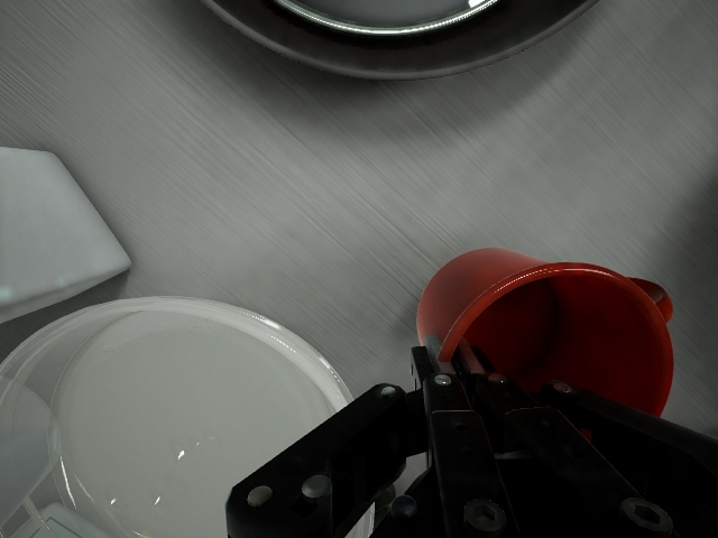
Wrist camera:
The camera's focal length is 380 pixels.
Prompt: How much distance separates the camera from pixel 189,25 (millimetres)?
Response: 248

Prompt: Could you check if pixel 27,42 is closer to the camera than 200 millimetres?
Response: No

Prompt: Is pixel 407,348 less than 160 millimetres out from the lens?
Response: No

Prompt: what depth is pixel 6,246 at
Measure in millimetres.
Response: 202

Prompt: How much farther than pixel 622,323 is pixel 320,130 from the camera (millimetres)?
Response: 106

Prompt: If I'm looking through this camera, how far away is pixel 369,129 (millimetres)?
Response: 258

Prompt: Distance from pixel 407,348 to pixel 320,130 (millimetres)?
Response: 170

